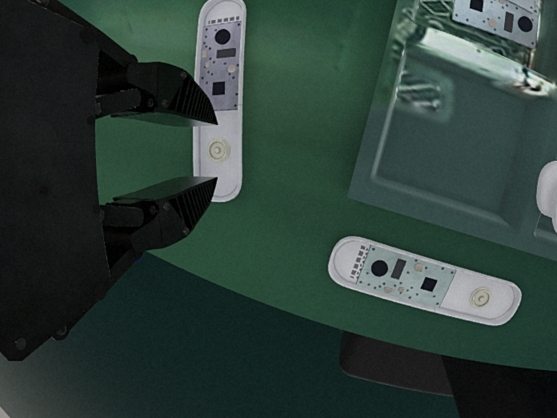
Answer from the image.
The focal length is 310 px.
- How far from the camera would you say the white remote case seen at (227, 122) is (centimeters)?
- Approx. 21.0 cm.
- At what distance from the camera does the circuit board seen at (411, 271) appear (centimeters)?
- Approx. 19.7 cm.
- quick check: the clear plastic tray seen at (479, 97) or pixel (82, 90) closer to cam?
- Pixel (82, 90).
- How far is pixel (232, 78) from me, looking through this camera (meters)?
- Approx. 0.201 m.
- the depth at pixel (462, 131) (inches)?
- Approx. 6.7 in.
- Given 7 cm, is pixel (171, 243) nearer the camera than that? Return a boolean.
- False
